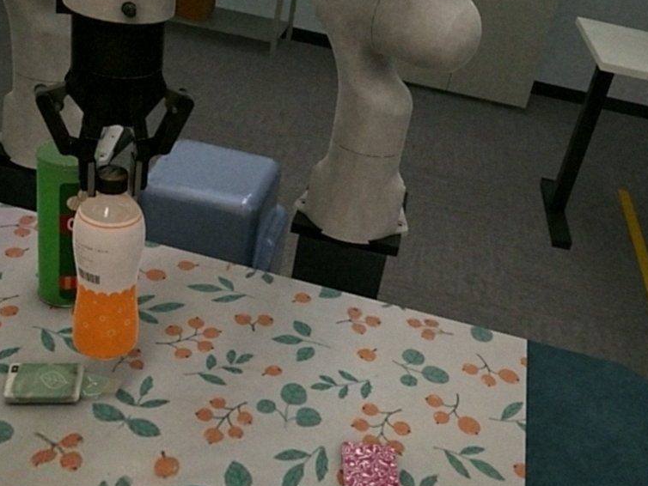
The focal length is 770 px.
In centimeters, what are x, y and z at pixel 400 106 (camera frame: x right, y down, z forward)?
(10.9, -19.6, 110.0)

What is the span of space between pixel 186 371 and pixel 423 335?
31.9cm

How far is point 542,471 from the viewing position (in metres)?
0.841

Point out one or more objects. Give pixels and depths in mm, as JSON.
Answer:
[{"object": "orange white drink bottle", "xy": [100, 310], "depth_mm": 758}]

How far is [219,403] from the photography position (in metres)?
0.849

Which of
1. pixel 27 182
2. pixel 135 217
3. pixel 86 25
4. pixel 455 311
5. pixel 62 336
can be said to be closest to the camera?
pixel 86 25

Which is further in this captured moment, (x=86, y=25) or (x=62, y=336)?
(x=62, y=336)

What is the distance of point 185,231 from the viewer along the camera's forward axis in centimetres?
127.9

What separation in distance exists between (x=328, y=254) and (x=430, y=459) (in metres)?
0.440

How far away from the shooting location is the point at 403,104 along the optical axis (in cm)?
110.4

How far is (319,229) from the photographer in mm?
1190

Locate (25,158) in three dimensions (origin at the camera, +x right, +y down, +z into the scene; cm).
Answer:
(-46.3, -13.1, 120.8)

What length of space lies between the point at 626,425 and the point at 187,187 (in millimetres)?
740

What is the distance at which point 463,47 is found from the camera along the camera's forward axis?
1.004 m

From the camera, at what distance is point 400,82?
1.126 meters

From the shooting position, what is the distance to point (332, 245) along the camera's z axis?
1189mm

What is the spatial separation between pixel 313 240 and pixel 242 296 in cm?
20.0

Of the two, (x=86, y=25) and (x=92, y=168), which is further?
(x=92, y=168)
